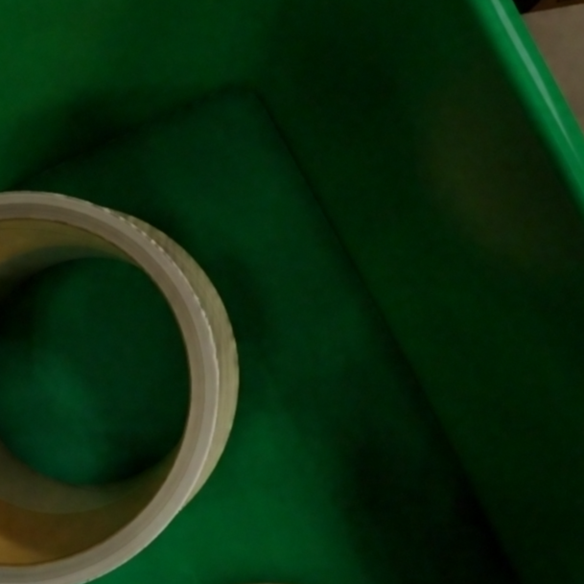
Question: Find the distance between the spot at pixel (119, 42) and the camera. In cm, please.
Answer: 21.7

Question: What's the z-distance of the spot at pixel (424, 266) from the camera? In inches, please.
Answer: 8.4

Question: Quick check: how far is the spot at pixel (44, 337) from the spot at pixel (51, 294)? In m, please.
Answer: 0.015

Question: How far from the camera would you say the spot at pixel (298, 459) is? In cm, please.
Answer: 27.0

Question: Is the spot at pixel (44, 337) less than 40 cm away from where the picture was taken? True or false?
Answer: true

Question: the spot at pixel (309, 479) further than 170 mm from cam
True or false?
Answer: true

